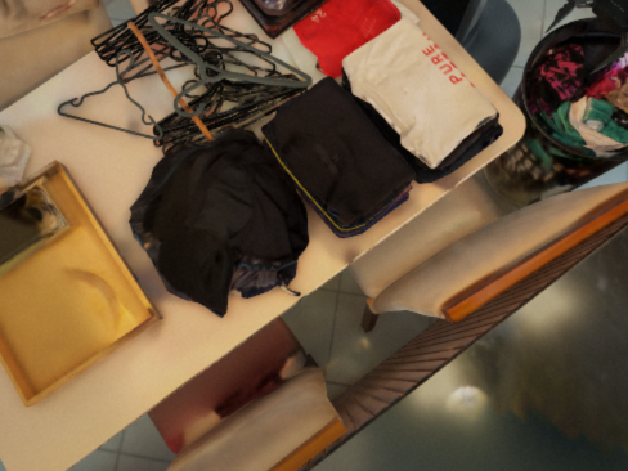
Query: With the gripper opened to 7cm, will the dark red patterned garment at pixel (563, 76) fit between the fingers?
1) Yes
2) No
Result: 2
Query: hey which is further back, the beige upholstered chair at pixel (434, 278) or the dark red patterned garment at pixel (563, 76)
1) the beige upholstered chair
2) the dark red patterned garment
Result: 2
Query: How far into the scene is the yellow wooden tray at pixel (64, 317), counting from the camera?
1) 53.3cm
2) 25.8cm
3) 12.5cm
4) 109.9cm
Result: 4
